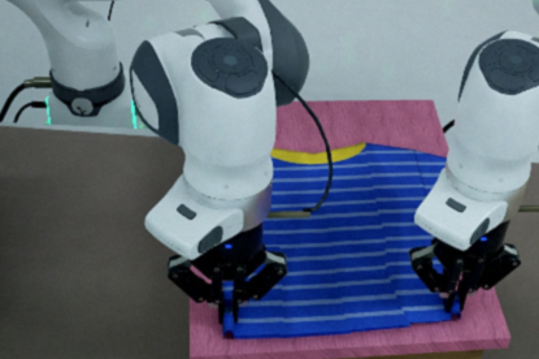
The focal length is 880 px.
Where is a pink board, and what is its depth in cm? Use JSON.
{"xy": [464, 353], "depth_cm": 111.4}
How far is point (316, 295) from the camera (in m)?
1.076
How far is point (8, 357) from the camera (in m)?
1.109
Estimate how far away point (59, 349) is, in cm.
112.5
